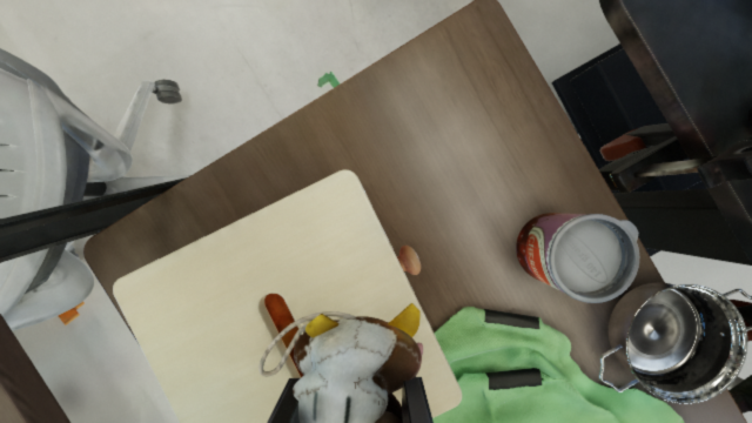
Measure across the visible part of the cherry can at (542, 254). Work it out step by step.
Actual size ~ 5.8 cm
Edges: (536, 279), (554, 212)
Size in pixels = sqrt((554 - 536)**2 + (279 - 212)**2) = 69 px
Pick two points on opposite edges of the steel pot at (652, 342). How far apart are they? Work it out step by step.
Actual size ~ 9.9 cm
Edges: (670, 401), (682, 284)
Size in pixels = sqrt((682 - 670)**2 + (401 - 284)**2) = 118 px
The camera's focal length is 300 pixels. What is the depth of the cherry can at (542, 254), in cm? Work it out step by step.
Distance from the camera = focal length * actual size / size in pixels = 300 * 5.8 / 69 = 25.2 cm
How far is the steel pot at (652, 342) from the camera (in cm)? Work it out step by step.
Distance from the camera = focal length * actual size / size in pixels = 300 * 9.9 / 118 = 25.2 cm
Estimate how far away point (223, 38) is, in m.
0.97
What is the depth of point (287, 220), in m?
0.16
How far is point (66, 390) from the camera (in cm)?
98.0
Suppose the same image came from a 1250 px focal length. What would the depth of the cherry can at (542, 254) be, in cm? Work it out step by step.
Distance from the camera = focal length * actual size / size in pixels = 1250 * 5.8 / 69 = 105.1 cm
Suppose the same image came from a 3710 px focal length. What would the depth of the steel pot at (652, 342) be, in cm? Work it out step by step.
Distance from the camera = focal length * actual size / size in pixels = 3710 * 9.9 / 118 = 311.3 cm
